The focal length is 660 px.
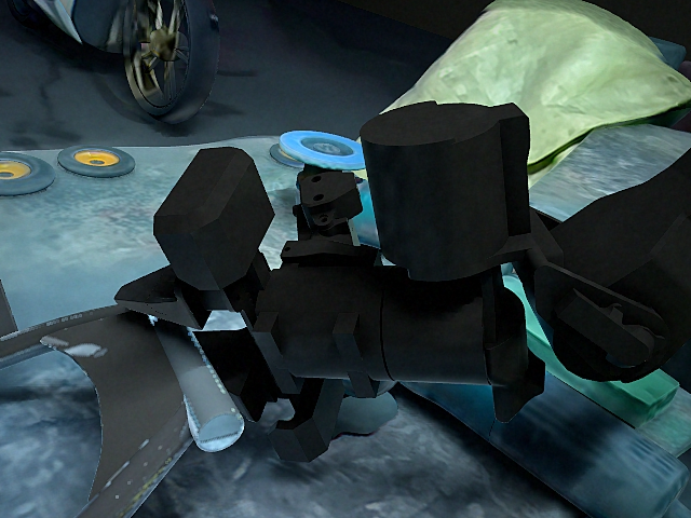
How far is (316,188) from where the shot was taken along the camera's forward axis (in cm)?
35.6

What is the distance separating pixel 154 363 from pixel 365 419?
2.271 feet

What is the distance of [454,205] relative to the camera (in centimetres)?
25.7

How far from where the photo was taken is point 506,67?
1.426 metres

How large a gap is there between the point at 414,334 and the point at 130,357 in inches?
6.02

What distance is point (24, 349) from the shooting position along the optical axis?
381 millimetres

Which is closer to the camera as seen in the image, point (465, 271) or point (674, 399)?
point (465, 271)

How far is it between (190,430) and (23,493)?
12.5 centimetres

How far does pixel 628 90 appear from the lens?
4.575ft

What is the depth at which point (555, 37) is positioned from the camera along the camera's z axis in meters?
1.458

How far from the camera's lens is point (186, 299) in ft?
1.004

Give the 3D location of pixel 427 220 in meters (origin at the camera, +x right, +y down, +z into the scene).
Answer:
(0.032, -0.015, 0.261)

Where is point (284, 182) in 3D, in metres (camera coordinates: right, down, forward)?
(-0.075, -0.094, 0.809)

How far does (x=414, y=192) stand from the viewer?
25.6 centimetres

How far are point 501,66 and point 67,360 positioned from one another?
3.958 feet

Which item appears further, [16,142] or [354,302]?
[16,142]

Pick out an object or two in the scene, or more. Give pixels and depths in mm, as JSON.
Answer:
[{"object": "yellow centred grinding disc", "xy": [113, 168], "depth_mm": 736}]

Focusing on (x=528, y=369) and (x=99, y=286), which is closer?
(x=528, y=369)
